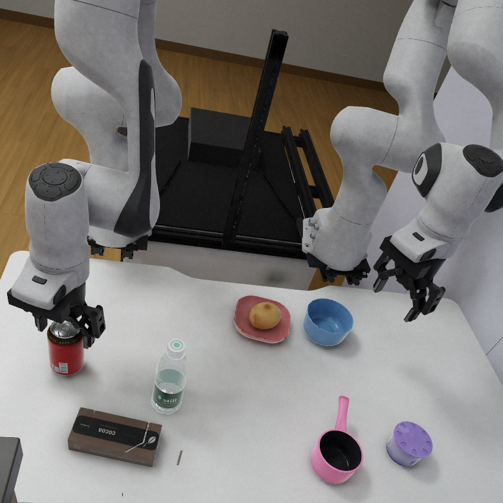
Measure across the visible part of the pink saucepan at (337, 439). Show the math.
Actual size ~ 7.8 cm
Opposite edges: (323, 432), (362, 452)
Apparent size = sqrt((362 - 323)**2 + (452 - 432)**2) = 44 px
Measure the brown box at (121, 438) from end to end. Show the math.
Actual size ~ 15.0 cm
Opposite edges: (72, 427), (157, 446)
Apparent size = sqrt((157 - 72)**2 + (446 - 427)**2) = 87 px
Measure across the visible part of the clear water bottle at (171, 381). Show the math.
Actual size ~ 5.6 cm
Opposite edges: (154, 379), (185, 384)
Apparent size = sqrt((185 - 154)**2 + (384 - 379)**2) = 31 px
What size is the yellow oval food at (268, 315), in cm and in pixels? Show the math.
Actual size ~ 7.2 cm
Opposite edges: (249, 315), (280, 315)
Apparent size = 280 - 249 = 31 px
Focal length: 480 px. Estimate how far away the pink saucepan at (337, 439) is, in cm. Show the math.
Depth = focal length * actual size / apparent size = 480 * 7.8 / 44 = 85.1 cm
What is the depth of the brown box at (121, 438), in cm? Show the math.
Depth = focal length * actual size / apparent size = 480 * 15.0 / 87 = 82.8 cm
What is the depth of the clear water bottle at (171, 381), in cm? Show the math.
Depth = focal length * actual size / apparent size = 480 * 5.6 / 31 = 86.7 cm
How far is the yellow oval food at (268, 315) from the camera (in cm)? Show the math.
Depth = focal length * actual size / apparent size = 480 * 7.2 / 31 = 111.5 cm
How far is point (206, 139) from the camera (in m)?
1.556
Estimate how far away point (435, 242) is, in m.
0.815
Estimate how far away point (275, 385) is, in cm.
101.5
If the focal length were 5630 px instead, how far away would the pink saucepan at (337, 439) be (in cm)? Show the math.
Depth = focal length * actual size / apparent size = 5630 * 7.8 / 44 = 998.0 cm
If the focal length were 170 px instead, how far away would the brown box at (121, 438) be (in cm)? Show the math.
Depth = focal length * actual size / apparent size = 170 * 15.0 / 87 = 29.3 cm
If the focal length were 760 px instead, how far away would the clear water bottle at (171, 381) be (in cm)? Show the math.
Depth = focal length * actual size / apparent size = 760 * 5.6 / 31 = 137.3 cm
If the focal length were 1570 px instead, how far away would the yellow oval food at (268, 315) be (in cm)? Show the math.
Depth = focal length * actual size / apparent size = 1570 * 7.2 / 31 = 364.6 cm
